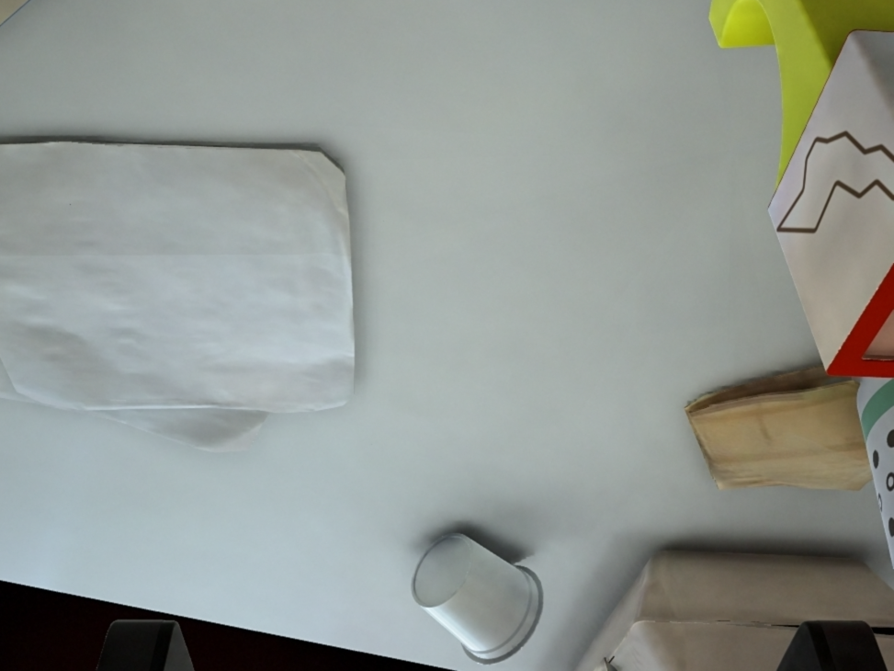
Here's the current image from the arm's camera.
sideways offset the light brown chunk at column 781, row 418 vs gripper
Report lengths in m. right 0.129 m
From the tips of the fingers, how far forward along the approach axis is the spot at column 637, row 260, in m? 0.189 m
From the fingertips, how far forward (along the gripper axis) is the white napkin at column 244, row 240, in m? 0.180 m
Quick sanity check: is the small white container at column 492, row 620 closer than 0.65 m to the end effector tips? yes
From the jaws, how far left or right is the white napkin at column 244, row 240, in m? left 0.063 m
